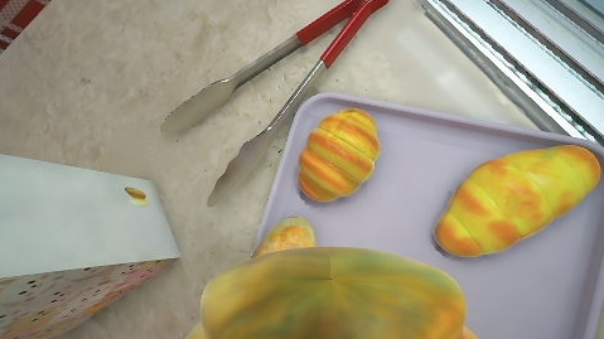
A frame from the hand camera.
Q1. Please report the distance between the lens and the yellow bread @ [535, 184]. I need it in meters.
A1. 0.226m

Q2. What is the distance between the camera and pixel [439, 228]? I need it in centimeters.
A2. 25.9cm

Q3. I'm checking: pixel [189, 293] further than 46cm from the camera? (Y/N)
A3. N

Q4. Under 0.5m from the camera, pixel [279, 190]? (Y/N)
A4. Y

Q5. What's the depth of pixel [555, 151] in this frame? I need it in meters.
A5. 0.235m

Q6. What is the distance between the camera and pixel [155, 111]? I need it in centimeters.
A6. 40.6cm

